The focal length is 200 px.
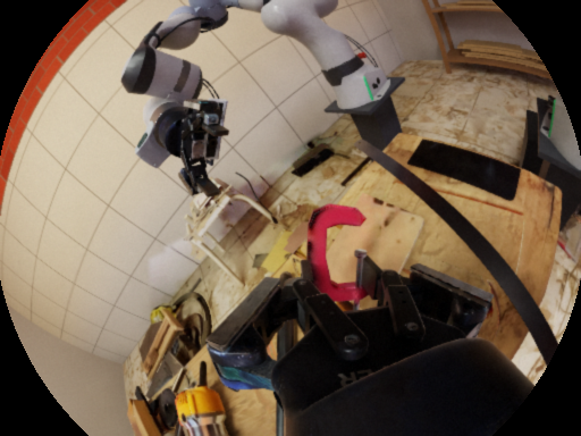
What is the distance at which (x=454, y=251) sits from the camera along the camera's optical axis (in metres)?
0.192

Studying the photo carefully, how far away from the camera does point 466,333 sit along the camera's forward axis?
0.193 feet

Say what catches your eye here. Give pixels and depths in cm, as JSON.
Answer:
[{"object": "long metal ruler", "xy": [489, 259], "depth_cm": 15.5}, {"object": "yellow trim router", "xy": [195, 414], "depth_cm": 17.2}, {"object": "red clamp", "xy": [319, 260], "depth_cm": 15.4}]

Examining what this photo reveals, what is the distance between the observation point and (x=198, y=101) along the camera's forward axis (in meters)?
0.219

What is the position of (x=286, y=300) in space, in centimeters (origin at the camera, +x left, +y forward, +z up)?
(0.2, 10.8, -4.6)

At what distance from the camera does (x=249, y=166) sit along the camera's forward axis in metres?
1.480

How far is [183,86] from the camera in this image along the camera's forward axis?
0.311 metres

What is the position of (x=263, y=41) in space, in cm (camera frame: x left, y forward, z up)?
(19.3, 108.4, 127.7)

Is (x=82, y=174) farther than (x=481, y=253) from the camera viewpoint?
Yes

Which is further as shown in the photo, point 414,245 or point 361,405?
point 414,245

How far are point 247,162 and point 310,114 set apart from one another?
65.9 cm

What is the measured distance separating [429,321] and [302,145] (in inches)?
66.42

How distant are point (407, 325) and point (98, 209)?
66.36 inches

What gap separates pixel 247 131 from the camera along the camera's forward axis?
135.8 centimetres

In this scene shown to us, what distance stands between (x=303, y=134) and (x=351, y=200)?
1410 millimetres

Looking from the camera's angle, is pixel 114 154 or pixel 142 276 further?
pixel 142 276

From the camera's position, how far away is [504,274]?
0.134 metres

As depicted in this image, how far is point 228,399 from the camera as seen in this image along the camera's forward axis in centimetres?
23.4
